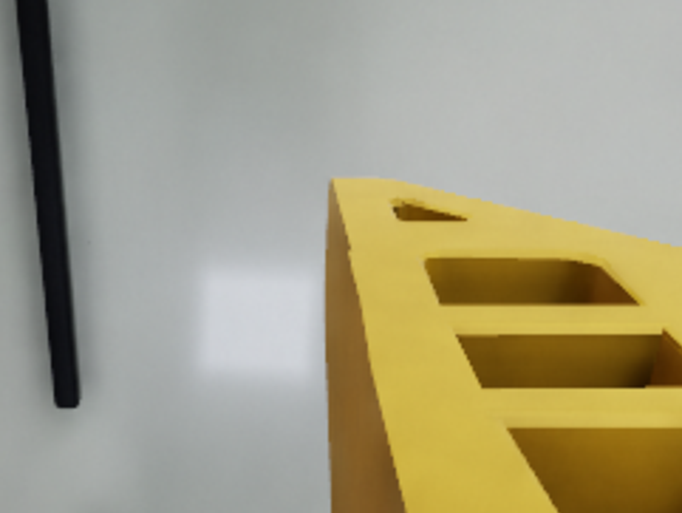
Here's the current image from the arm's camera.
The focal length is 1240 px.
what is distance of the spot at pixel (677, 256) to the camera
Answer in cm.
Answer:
The depth is 7.6 centimeters.
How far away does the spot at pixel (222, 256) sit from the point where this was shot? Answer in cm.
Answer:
29.6 centimeters.
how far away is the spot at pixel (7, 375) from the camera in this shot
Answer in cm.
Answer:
About 31.3 centimeters.
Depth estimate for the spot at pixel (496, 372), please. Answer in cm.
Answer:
I'd estimate 6.6 centimeters.
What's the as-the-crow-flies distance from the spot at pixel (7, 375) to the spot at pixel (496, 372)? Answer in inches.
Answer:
Approximately 10.5 inches.
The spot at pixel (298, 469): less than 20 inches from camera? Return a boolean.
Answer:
True
